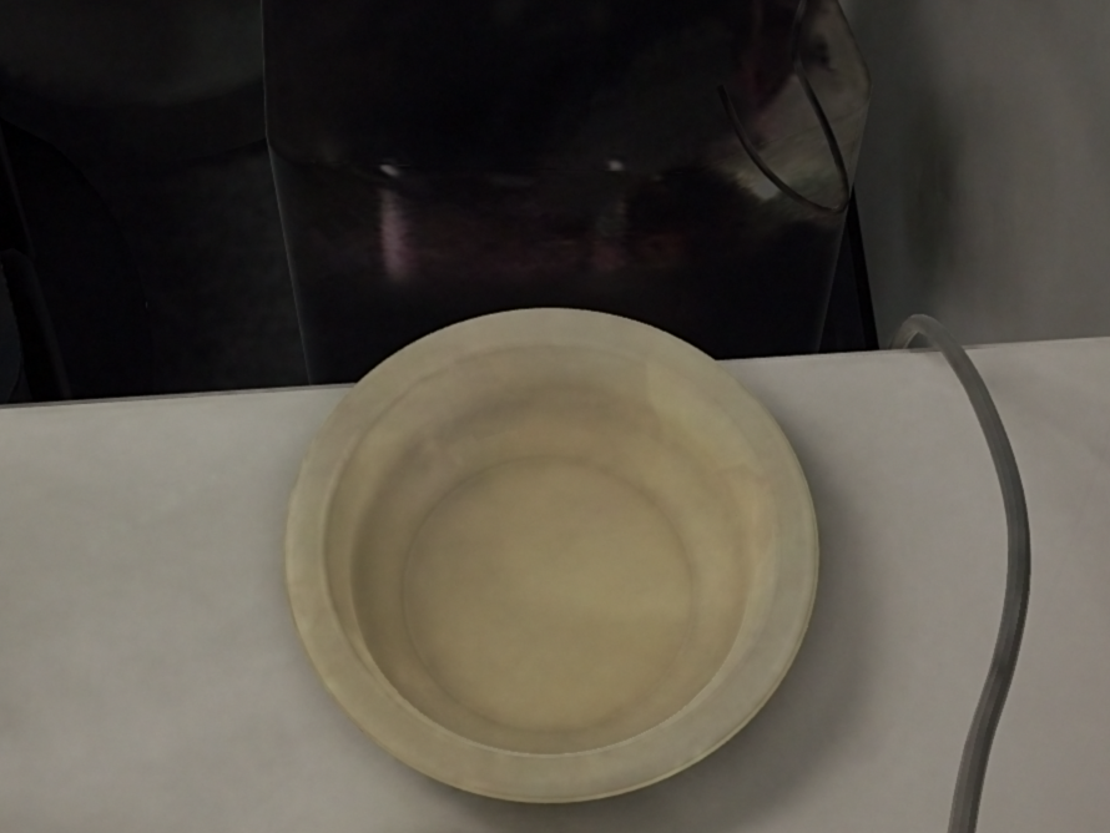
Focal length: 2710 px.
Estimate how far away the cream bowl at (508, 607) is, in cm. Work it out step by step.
True span ~ 15.9 cm
Edges: (283, 555), (819, 555)
Apparent span = 819 - 283 = 536 px
Distance = focal length * true span / apparent span = 2710 * 15.9 / 536 = 80.4 cm
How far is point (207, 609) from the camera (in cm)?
84.7
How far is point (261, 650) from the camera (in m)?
0.839
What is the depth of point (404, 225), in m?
1.307
